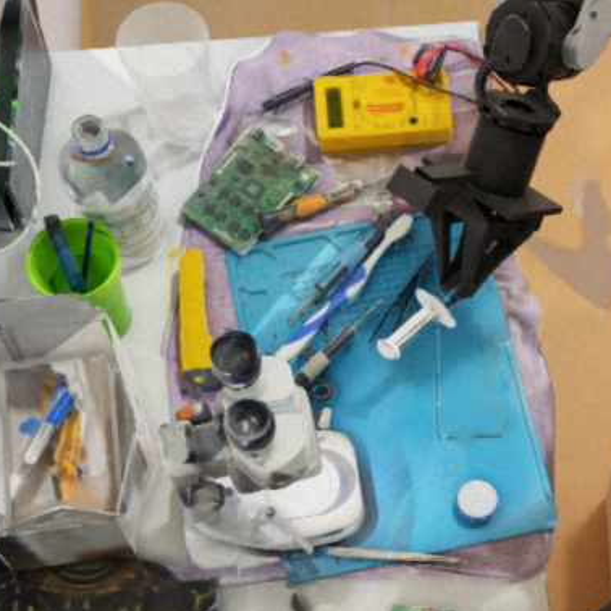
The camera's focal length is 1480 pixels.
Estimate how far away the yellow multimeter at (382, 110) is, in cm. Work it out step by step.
Real span ≈ 12.5 cm
Endpoints: (315, 116), (450, 105)
Apparent span = √((450 - 315)² + (116 - 105)²) = 135 px
Distance = focal length × real span / apparent span = 1480 × 12.5 / 135 = 137.0 cm
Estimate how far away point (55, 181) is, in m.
1.378
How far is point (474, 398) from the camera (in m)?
1.282
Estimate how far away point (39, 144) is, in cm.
138.4
